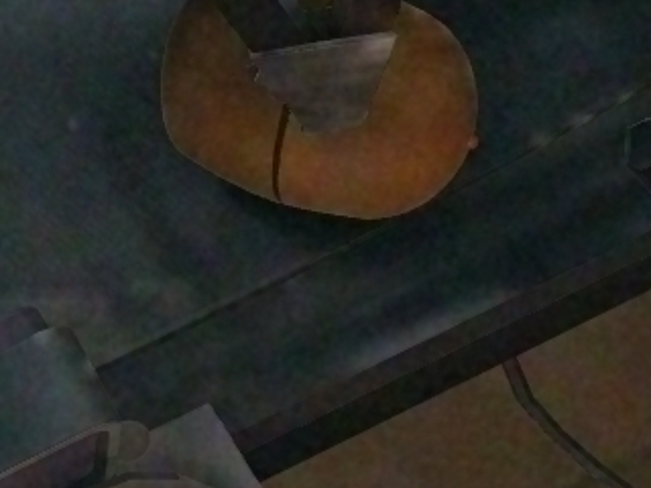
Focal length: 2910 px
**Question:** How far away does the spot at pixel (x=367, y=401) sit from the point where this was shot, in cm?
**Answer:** 57.9

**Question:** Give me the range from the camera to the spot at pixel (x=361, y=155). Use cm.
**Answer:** 55.3

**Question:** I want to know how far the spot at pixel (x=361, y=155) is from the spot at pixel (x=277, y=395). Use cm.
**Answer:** 5.0

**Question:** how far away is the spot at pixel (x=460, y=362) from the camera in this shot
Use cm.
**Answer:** 58.7

